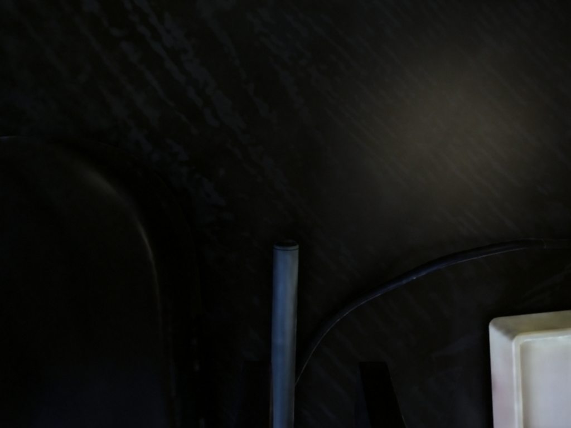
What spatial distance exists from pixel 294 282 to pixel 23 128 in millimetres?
117

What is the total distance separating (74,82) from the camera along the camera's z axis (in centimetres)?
16.3

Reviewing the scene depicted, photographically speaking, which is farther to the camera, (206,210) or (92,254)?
(206,210)

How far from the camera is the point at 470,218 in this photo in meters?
0.173

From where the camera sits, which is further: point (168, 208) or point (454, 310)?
point (454, 310)

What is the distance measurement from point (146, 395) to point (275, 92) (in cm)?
11.3

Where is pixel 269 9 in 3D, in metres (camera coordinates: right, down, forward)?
(-0.006, -0.076, 0.163)

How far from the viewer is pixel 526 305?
177mm

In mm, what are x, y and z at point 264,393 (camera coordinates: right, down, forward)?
(-5, 40, 96)

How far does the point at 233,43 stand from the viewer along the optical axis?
163mm

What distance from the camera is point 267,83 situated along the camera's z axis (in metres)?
0.165

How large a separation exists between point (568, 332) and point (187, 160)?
0.154m

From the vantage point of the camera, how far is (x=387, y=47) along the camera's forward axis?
0.165 meters

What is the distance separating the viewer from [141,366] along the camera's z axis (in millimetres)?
127

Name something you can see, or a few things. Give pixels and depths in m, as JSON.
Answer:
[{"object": "black cable", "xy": [406, 278], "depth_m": 0.161}, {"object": "blue pen", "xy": [284, 410], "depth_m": 0.164}]

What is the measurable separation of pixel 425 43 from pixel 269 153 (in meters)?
0.072

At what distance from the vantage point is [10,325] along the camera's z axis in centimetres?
12.7
